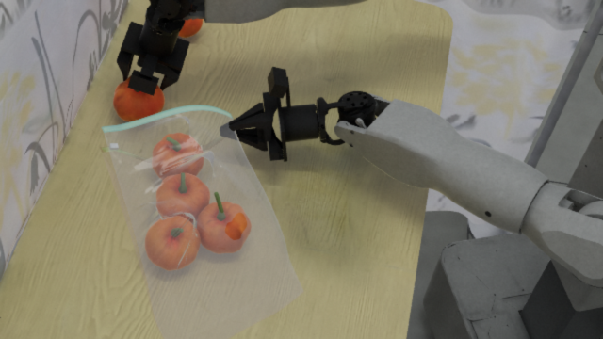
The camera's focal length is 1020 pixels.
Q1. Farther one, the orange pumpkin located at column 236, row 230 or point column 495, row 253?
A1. Point column 495, row 253.

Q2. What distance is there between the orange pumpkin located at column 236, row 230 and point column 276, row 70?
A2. 0.26 metres.

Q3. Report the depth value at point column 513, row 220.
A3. 1.50 metres.

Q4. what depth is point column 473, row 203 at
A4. 1.52 metres.

